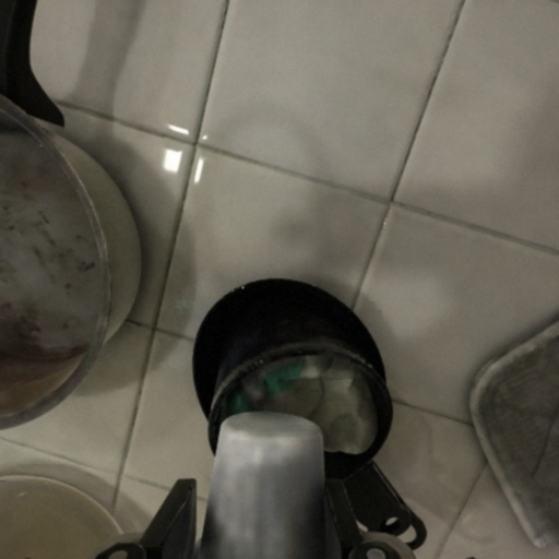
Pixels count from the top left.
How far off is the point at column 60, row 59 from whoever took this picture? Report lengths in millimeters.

185 millimeters.

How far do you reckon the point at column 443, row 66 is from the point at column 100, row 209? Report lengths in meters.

0.182 meters.

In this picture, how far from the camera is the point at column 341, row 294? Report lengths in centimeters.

20.3 centimeters.

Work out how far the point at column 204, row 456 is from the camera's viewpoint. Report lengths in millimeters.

232 millimeters.

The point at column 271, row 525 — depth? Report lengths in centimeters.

10.1 centimeters.

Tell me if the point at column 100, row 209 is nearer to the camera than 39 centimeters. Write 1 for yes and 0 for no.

1

